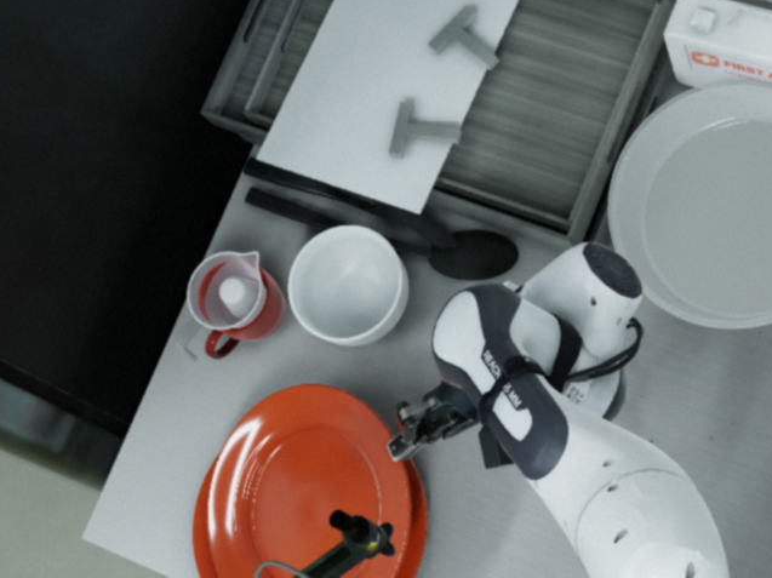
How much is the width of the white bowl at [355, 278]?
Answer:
around 13 centimeters
